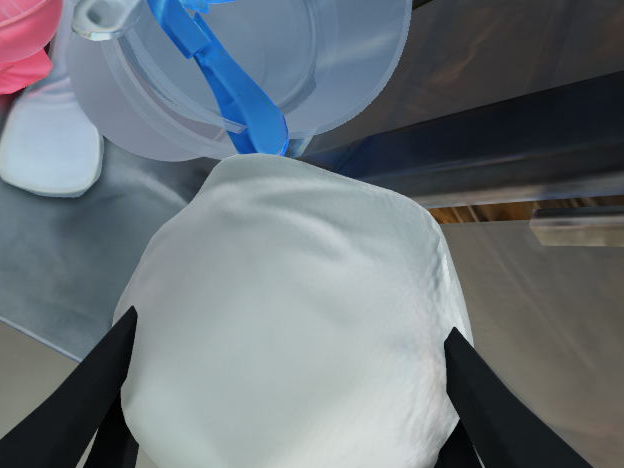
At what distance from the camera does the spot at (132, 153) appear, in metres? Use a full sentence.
Seen from the camera, the spot at (132, 153) lies at a depth of 0.393 meters.
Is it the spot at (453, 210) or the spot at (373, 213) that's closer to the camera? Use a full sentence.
The spot at (453, 210) and the spot at (373, 213) differ in depth, and the closer of them is the spot at (373, 213).
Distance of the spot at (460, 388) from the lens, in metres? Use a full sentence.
Measured from the camera, the spot at (460, 388) is 0.090 meters away.
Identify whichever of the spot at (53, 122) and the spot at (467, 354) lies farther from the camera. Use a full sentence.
In terms of distance to the camera, between the spot at (53, 122) and the spot at (467, 354) the larger belongs to the spot at (53, 122).
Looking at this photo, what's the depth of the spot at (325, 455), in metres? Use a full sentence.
The spot at (325, 455) is at a depth of 0.090 meters.
